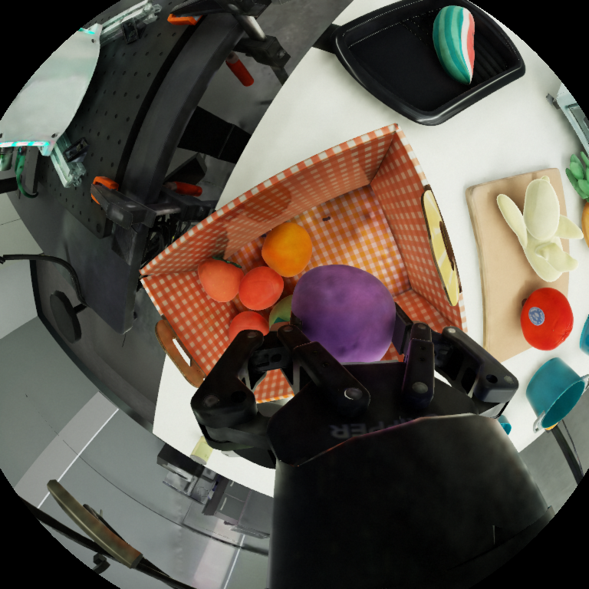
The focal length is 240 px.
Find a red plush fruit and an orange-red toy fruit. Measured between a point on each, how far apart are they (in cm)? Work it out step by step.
Red plush fruit: pixel (256, 284), depth ≈ 22.5 cm
Orange-red toy fruit: pixel (218, 282), depth ≈ 23.3 cm
Offset in the image plane ≈ 4.2 cm
Depth offset = 23.3 - 22.5 = 0.8 cm
Total distance = sqrt(offset in the image plane^2 + depth offset^2) = sqrt(4.2^2 + 0.8^2) = 4.3 cm
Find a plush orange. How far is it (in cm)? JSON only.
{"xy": [284, 248], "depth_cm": 21.0}
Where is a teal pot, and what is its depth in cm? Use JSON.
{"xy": [539, 396], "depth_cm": 21.6}
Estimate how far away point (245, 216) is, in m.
0.186
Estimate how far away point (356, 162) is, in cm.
15.4
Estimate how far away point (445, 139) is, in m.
0.181
